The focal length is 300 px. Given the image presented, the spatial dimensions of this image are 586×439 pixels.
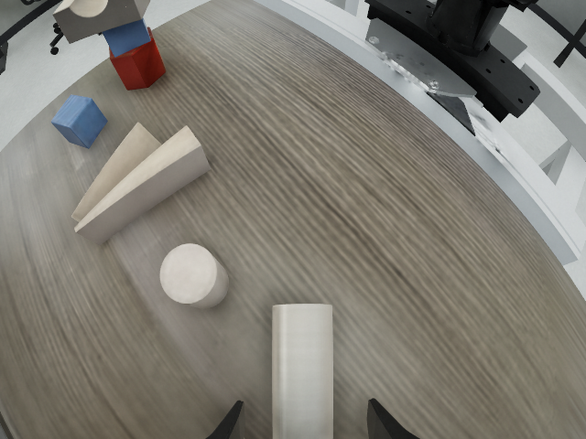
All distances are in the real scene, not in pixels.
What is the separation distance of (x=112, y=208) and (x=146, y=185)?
0.025 m

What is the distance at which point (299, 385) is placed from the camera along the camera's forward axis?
11.5 centimetres

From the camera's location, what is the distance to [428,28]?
0.731 feet

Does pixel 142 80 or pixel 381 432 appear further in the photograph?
pixel 142 80

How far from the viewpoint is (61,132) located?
0.179 meters

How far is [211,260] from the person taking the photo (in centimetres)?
13.5

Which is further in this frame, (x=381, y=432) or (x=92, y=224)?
(x=92, y=224)

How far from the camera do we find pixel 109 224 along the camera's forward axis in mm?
157

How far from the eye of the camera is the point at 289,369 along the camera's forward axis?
0.119m

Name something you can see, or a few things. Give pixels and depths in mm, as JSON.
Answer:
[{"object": "blue box", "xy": [78, 125], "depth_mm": 172}, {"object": "tall wooden cylinder", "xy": [291, 338], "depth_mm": 124}, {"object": "wooden wedge", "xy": [172, 168], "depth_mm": 159}, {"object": "short wooden cylinder", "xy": [184, 266], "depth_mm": 133}, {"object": "red hexagonal block", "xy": [150, 65], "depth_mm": 200}]

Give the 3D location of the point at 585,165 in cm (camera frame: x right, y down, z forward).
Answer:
(39.0, -7.3, 25.8)

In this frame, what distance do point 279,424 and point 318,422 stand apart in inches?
0.69

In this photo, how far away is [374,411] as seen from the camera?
0.098 meters

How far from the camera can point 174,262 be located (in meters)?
0.134

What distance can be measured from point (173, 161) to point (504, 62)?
31.3 centimetres

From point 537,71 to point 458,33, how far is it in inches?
6.87

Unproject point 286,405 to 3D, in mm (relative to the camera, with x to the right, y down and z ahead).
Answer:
(-3, 82, 114)

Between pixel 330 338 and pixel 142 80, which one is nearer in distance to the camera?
pixel 330 338
